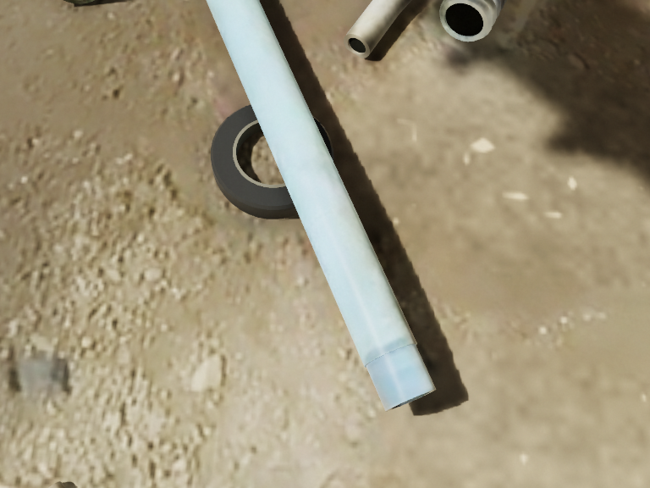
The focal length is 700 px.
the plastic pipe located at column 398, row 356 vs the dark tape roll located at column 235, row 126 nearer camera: the plastic pipe
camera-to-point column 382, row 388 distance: 34.3 centimetres
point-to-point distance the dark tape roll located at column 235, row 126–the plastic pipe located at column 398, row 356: 16.4 centimetres
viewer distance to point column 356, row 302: 35.0 centimetres
